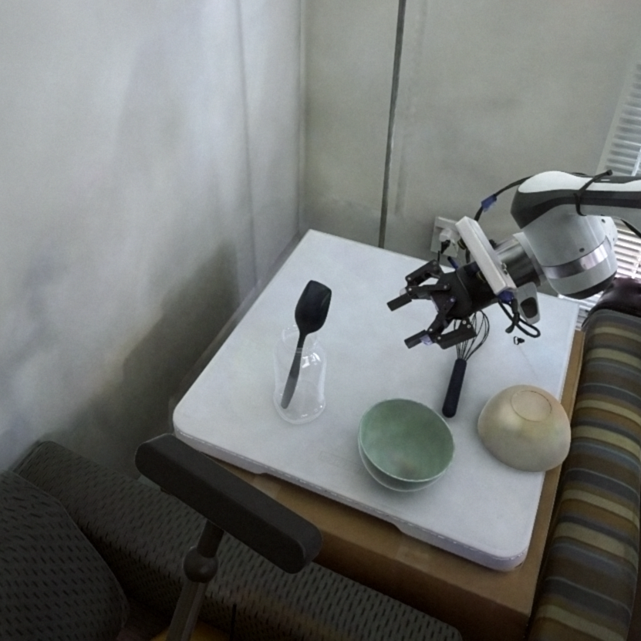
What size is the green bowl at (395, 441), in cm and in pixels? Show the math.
Physical size ~ 15.1 cm
Edge pixels: (368, 408), (438, 478)
Size in pixels = sqrt((438 - 368)**2 + (478 - 408)**2) = 99 px
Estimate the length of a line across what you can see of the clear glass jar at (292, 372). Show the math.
Physical size ~ 8.2 cm
Edge pixels: (274, 372), (325, 372)
Size in pixels = 325 - 274 = 51 px
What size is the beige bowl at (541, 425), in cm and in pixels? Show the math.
Physical size ~ 13.8 cm
Edge pixels: (508, 465), (546, 390)
Size in pixels = sqrt((546 - 508)**2 + (465 - 390)**2) = 84 px
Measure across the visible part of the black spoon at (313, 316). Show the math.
Physical size ~ 5.2 cm
Edge pixels: (294, 310), (325, 320)
Size in pixels = sqrt((325 - 294)**2 + (320 - 310)**2) = 33 px
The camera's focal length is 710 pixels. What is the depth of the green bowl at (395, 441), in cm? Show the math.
Depth = focal length * physical size / size in pixels = 710 * 15.1 / 99 = 108.3 cm
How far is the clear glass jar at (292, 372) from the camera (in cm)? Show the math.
Depth = focal length * physical size / size in pixels = 710 * 8.2 / 51 = 114.2 cm
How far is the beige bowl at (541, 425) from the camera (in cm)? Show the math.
Depth = focal length * physical size / size in pixels = 710 * 13.8 / 84 = 116.6 cm
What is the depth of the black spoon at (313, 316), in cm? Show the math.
Depth = focal length * physical size / size in pixels = 710 * 5.2 / 33 = 111.9 cm
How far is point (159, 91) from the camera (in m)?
1.30
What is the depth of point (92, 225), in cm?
121.9
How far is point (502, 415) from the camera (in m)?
1.13
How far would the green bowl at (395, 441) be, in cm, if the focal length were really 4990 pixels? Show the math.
Depth = focal length * physical size / size in pixels = 4990 * 15.1 / 99 = 761.1 cm
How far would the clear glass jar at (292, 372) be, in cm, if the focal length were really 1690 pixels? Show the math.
Depth = focal length * physical size / size in pixels = 1690 * 8.2 / 51 = 271.7 cm
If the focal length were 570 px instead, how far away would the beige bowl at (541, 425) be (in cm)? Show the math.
Depth = focal length * physical size / size in pixels = 570 * 13.8 / 84 = 93.6 cm
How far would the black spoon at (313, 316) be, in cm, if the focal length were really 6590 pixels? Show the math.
Depth = focal length * physical size / size in pixels = 6590 * 5.2 / 33 = 1038.4 cm
